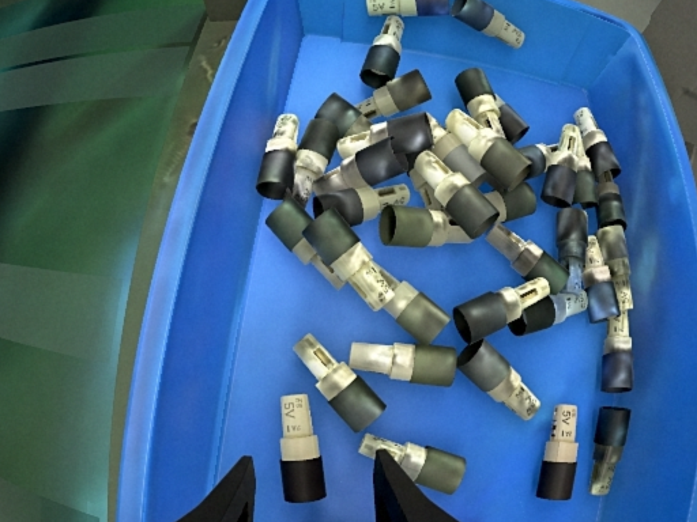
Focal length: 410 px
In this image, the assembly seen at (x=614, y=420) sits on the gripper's right.
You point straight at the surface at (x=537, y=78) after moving 7.1 inches to the right and 6.0 inches up.
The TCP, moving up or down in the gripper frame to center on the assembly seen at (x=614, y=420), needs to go 2.0 inches down.
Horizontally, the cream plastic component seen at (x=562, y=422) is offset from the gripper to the right.
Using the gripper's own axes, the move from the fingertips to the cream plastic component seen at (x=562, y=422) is 5.6 inches to the right, 2.0 inches down and 2.5 inches forward.
